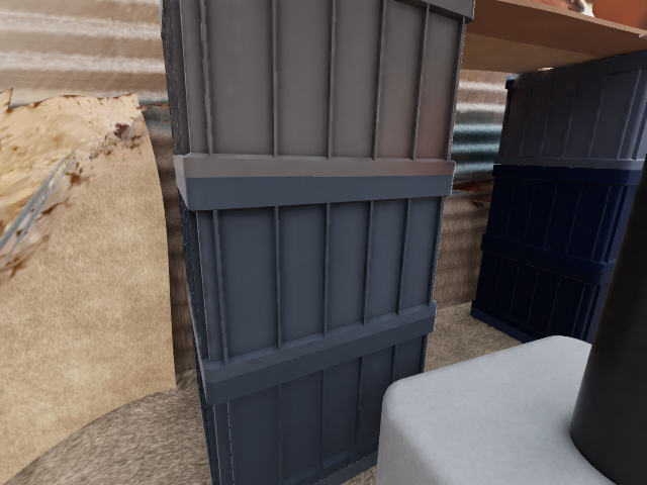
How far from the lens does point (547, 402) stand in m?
0.469

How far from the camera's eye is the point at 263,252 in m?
0.435

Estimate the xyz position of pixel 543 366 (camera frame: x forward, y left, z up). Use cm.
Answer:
(55.1, -38.4, -21.6)

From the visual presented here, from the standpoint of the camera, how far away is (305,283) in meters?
0.481

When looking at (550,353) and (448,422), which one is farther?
(550,353)

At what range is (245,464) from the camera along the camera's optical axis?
0.510 metres

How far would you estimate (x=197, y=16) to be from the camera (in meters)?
0.335

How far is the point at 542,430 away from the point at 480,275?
0.902m

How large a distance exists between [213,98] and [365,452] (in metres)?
0.682

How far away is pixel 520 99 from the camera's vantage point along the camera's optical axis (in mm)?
1040

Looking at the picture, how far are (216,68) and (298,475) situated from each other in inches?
25.97

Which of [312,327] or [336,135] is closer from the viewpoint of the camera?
[336,135]

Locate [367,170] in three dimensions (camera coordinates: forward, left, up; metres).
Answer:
(0.472, -0.066, 0.108)

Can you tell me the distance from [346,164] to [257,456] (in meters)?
0.488

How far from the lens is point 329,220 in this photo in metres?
0.463

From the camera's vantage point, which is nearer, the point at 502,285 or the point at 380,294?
the point at 380,294

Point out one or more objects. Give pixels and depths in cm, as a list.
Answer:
- crate (280, 259): 45.0 cm

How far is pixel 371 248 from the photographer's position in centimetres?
52.7
